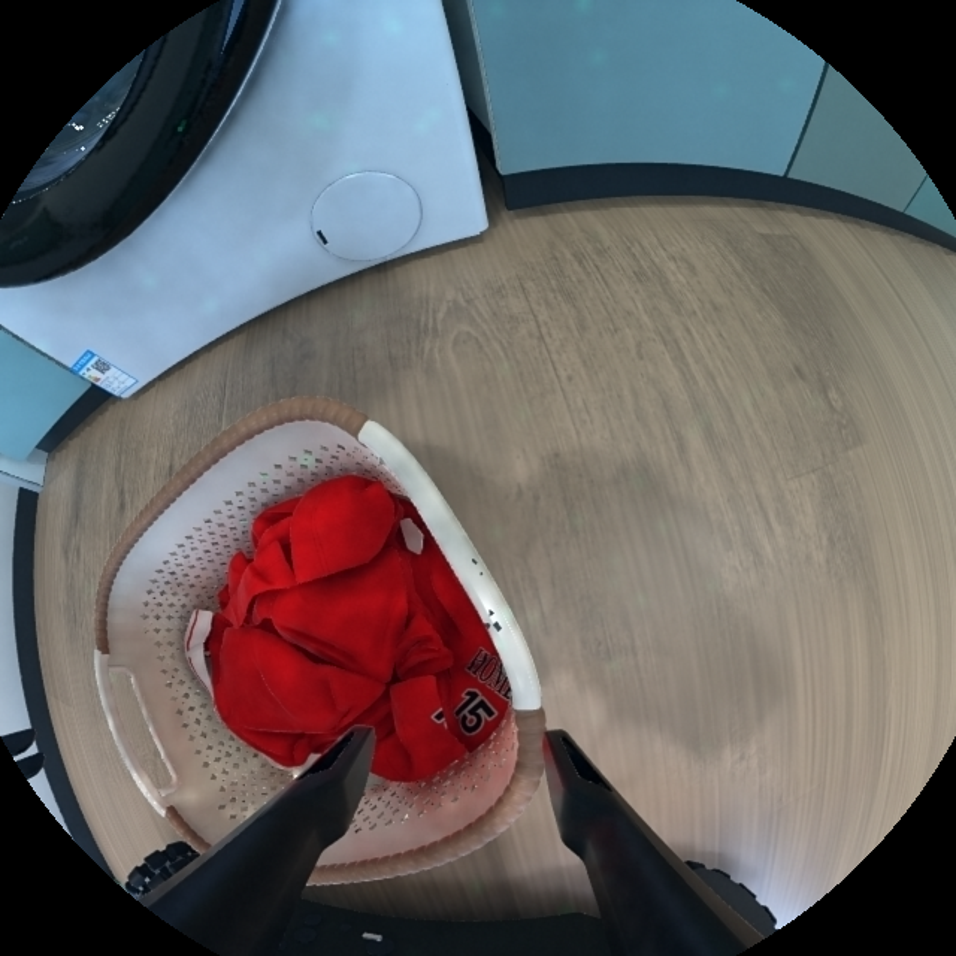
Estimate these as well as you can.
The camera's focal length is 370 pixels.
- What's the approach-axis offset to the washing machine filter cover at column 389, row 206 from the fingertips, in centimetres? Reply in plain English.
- The washing machine filter cover at column 389, row 206 lies ahead of the gripper tips, along the gripper axis, by 20 centimetres.
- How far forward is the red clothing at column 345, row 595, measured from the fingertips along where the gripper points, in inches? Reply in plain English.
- Along the gripper's pointing direction, the red clothing at column 345, row 595 lies ahead of the fingertips by 5 inches.
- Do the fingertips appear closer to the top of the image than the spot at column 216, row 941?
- Yes.
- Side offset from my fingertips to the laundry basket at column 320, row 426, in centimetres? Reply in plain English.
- To line the gripper up with the laundry basket at column 320, row 426, it needs to move 7 centimetres left.
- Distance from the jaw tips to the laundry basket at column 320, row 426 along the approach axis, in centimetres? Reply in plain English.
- For the fingertips to be even with the laundry basket at column 320, row 426, the arm must advance 10 centimetres.
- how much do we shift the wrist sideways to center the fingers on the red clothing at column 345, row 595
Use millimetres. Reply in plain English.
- The left-right offset of the red clothing at column 345, row 595 with respect to the end effector is 75 millimetres left.
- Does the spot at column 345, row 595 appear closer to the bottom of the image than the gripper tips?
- No.
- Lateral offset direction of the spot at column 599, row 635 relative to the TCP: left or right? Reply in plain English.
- To line up with the spot at column 599, row 635, the gripper must shift right.
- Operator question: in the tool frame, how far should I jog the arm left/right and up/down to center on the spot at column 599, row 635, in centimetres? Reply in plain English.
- To line the gripper up with the spot at column 599, row 635 in its own frame, it should move 9 centimetres right and 5 centimetres down.
